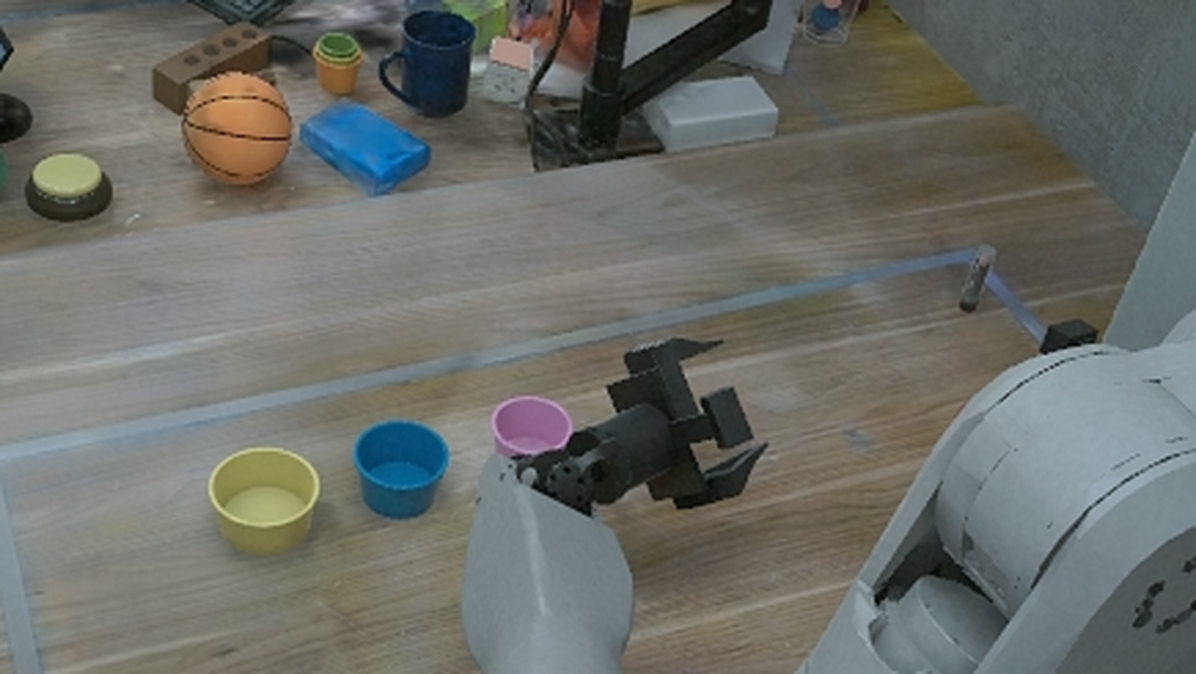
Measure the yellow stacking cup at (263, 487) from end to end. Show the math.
Real size ≈ 9.4 cm
Edges: (263, 449), (263, 555)
Size in the image = 555 − 449 = 106 px
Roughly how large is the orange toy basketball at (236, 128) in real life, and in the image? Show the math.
Real size ≈ 11.8 cm
Edges: (236, 71), (236, 184)
Size in the image = 184 − 71 = 113 px
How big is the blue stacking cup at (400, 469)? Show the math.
Real size ≈ 8.9 cm
Edges: (400, 421), (400, 519)
Size in the image = 519 − 421 = 98 px
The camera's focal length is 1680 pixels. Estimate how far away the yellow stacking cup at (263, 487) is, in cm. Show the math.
Depth = focal length × real size / size in the image = 1680 × 9.4 / 106 = 149.0 cm
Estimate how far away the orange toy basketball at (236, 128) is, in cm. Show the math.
Depth = focal length × real size / size in the image = 1680 × 11.8 / 113 = 175.4 cm
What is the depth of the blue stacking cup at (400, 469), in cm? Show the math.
Depth = focal length × real size / size in the image = 1680 × 8.9 / 98 = 152.6 cm
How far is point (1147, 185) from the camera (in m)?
1.903
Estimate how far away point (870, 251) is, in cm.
180.9
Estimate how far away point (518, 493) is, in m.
1.178
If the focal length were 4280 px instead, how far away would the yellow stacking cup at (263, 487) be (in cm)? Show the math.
Depth = focal length × real size / size in the image = 4280 × 9.4 / 106 = 379.5 cm
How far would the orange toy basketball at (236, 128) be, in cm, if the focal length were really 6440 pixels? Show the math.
Depth = focal length × real size / size in the image = 6440 × 11.8 / 113 = 672.5 cm
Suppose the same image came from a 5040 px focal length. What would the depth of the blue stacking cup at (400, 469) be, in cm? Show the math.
Depth = focal length × real size / size in the image = 5040 × 8.9 / 98 = 457.7 cm
